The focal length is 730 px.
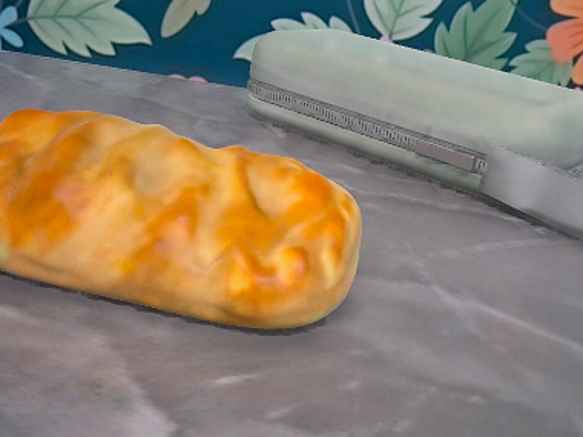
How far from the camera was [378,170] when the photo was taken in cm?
32.6

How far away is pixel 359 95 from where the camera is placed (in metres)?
0.329

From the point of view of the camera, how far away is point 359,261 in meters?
0.237

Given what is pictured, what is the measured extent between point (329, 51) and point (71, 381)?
22.3 centimetres

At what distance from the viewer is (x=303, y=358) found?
18.2cm

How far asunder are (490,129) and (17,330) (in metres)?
0.193

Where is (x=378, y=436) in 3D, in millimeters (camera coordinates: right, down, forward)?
(19, 47, 157)

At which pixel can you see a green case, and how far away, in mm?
[480, 134], 294 mm

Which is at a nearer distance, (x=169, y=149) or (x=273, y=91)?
(x=169, y=149)

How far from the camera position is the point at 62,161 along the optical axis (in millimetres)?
193

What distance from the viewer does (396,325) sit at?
0.661ft

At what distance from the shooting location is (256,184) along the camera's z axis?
19.8 centimetres

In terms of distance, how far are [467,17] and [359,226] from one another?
0.293 metres

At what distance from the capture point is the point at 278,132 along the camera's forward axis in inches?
14.29

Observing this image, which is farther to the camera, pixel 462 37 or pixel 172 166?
pixel 462 37

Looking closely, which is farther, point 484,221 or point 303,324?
point 484,221

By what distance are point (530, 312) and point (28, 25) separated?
1.273 ft

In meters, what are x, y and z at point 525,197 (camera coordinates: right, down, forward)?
(0.093, -0.009, 0.285)
